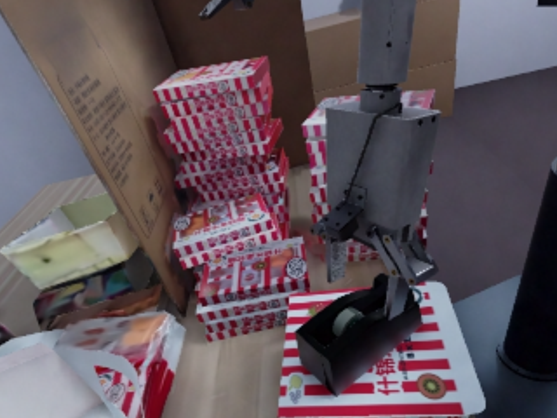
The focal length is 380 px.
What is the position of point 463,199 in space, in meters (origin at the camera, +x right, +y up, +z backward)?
(1.038, 0.026, -2.180)

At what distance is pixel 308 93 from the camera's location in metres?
1.187

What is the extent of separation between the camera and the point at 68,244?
66.6 cm

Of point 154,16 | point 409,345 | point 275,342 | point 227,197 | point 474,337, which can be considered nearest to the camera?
point 409,345

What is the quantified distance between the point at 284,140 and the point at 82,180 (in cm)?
94.6

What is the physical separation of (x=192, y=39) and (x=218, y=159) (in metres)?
0.398

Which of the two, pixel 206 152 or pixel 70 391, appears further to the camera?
pixel 206 152

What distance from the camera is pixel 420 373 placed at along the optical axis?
1.346 ft

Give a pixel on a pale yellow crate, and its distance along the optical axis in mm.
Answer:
(67, 239), 663 mm

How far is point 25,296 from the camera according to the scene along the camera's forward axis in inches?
38.21

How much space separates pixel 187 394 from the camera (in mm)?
600

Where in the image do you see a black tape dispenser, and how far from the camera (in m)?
[368, 338], 0.402 m

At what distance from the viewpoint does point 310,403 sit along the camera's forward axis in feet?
1.325

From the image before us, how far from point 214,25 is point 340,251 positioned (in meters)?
0.847

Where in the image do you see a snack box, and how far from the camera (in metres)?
[206,77], 0.803 metres

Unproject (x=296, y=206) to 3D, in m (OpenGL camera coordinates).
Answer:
(0.051, -0.005, -1.073)

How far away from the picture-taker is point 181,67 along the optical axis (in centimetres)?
111.3

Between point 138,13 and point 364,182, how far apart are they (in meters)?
0.783

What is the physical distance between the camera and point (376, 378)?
41.5 centimetres

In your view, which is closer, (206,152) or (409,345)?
(409,345)
